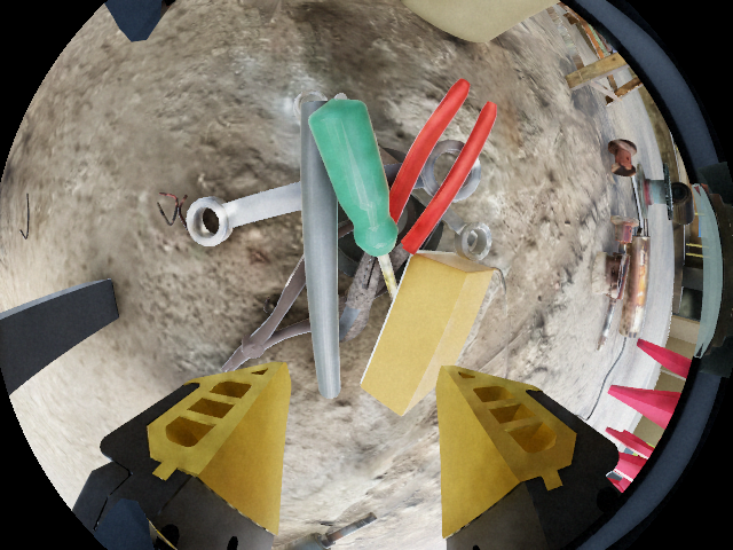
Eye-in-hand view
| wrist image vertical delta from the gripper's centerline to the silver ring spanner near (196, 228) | up 0.028m |
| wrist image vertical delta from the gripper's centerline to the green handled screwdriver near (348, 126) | up 0.090m |
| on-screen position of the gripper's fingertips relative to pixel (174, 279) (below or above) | below |
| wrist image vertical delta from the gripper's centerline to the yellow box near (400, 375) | down 0.088m |
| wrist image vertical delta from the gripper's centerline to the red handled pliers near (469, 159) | up 0.078m |
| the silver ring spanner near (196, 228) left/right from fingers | left 0.150m |
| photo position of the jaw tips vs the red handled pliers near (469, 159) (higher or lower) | lower |
